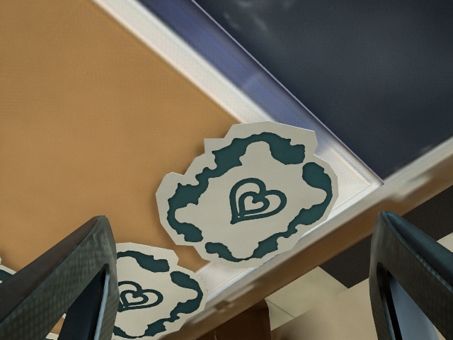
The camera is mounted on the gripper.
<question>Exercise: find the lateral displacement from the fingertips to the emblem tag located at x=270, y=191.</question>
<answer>right: 11 mm</answer>
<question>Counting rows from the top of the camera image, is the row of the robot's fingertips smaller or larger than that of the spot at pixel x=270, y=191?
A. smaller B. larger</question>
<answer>B.</answer>
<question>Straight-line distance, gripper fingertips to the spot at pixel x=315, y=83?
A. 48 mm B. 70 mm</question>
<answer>A.</answer>
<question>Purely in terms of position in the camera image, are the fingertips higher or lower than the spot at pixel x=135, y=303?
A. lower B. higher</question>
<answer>B.</answer>
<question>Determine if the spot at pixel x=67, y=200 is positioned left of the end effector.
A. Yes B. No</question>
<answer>A.</answer>
